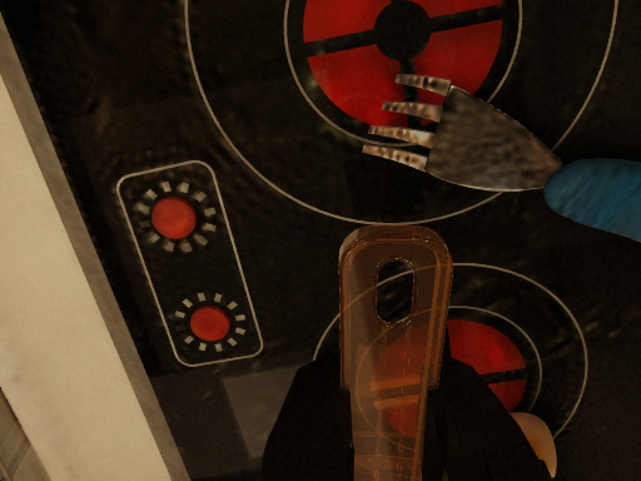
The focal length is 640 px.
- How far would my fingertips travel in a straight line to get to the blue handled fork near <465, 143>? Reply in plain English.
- The Euclidean distance from the gripper fingertips to the blue handled fork near <465, 143> is 6.9 cm.
